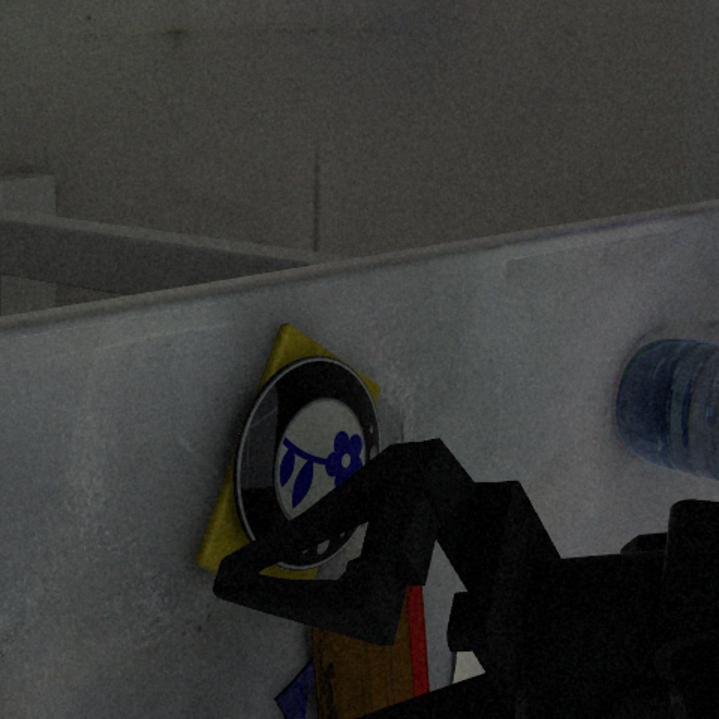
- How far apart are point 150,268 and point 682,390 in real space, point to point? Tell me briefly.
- About 44.7 centimetres.
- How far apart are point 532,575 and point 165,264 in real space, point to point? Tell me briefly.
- About 66.8 centimetres.
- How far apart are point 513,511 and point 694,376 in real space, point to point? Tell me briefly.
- About 33.6 centimetres.
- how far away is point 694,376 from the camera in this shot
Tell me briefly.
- Maybe 94.5 centimetres.
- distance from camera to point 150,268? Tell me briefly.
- Point 150,268 sits about 127.4 centimetres away.
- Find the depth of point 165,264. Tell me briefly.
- 126.5 centimetres, roughly.
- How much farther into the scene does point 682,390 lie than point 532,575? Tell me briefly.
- 30.8 centimetres farther.
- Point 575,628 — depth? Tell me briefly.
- About 61.7 centimetres.
